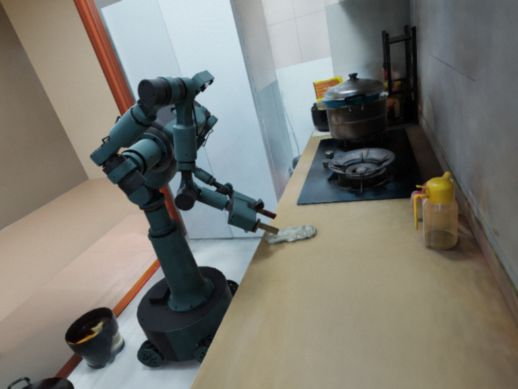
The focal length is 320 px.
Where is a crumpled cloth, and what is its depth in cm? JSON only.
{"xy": [283, 233], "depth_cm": 100.9}
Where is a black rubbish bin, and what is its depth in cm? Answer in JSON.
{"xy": [97, 330], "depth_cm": 176.1}
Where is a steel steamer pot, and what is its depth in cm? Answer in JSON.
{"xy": [344, 123], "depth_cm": 143.6}
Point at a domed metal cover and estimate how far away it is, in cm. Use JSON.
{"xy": [373, 85], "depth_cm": 137.4}
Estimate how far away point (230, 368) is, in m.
0.644
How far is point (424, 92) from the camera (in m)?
1.486
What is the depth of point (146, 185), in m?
1.351
